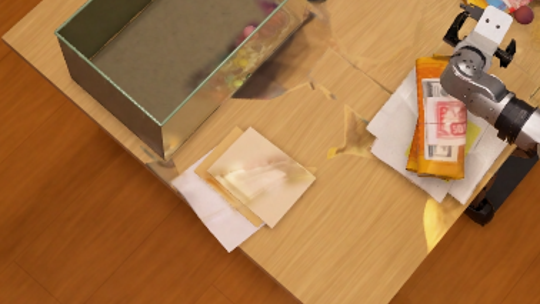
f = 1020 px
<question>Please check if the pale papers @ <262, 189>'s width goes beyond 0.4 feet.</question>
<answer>yes</answer>
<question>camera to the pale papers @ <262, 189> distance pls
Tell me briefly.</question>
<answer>Approximately 5.7 feet.</answer>
